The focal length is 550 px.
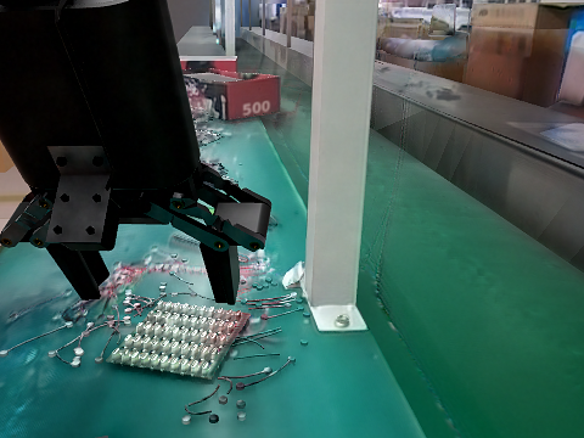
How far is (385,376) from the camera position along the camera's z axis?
38.2 centimetres

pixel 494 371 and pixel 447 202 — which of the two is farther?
pixel 447 202

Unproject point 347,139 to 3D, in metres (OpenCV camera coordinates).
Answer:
(0.042, -0.060, 0.414)

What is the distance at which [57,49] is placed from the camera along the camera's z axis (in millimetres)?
216

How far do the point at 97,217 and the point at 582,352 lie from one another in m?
0.660

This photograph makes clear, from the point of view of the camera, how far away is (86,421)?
0.334 metres

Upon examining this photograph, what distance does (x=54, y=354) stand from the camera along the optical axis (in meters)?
0.395

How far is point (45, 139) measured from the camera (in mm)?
251

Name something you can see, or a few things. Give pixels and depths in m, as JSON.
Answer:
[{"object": "white upright post", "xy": [329, 256], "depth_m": 0.447}, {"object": "scattered wired components", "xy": [111, 318], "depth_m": 0.442}, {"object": "circuit board", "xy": [159, 336], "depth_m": 0.415}]

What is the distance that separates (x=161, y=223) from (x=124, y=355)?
13.4 centimetres

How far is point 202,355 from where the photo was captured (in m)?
0.388

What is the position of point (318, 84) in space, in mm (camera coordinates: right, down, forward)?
(20, -100, 408)

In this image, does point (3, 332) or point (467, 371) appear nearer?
point (3, 332)

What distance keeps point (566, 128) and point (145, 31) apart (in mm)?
1283

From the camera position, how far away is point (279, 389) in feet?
1.202

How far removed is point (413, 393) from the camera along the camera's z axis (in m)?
0.612

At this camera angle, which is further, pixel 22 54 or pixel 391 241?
pixel 391 241

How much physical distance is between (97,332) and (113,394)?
8.2 centimetres
